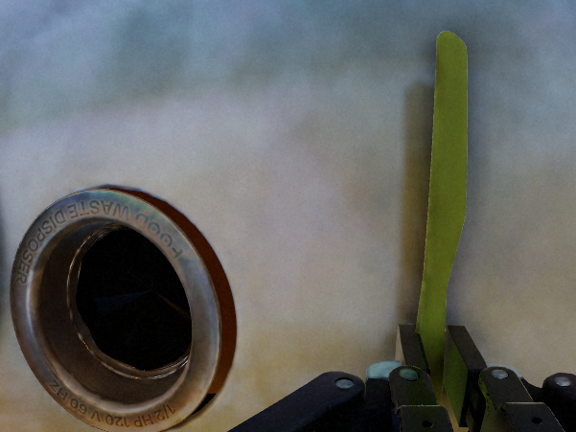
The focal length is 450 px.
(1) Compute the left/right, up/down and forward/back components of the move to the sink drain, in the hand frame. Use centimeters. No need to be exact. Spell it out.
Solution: Left seventeen centimetres; up zero centimetres; forward six centimetres.
